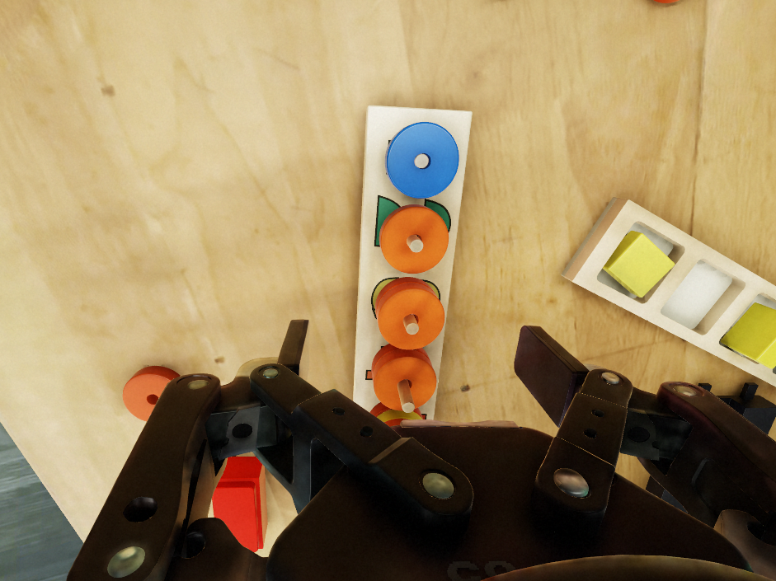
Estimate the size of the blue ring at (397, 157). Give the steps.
Actual span ≈ 3.6 cm
Opposite edges: (422, 121), (422, 198)
Span in pixels = 198 - 121 = 77 px
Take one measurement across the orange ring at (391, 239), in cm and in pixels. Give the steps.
Actual span ≈ 3.7 cm
Opposite edges: (413, 204), (413, 273)
Span in pixels = 273 - 204 = 69 px
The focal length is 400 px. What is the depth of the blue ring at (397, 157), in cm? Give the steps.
Depth = focal length · actual span / span in pixels = 400 · 3.6 / 77 = 18.7 cm
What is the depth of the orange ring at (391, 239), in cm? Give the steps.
Depth = focal length · actual span / span in pixels = 400 · 3.7 / 69 = 21.4 cm
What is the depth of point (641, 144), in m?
0.222
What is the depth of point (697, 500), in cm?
10.0
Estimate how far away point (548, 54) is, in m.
0.204
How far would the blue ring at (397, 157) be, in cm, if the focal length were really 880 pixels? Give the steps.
Depth = focal length · actual span / span in pixels = 880 · 3.6 / 77 = 41.1 cm
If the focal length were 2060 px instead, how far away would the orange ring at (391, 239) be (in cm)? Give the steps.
Depth = focal length · actual span / span in pixels = 2060 · 3.7 / 69 = 110.5 cm
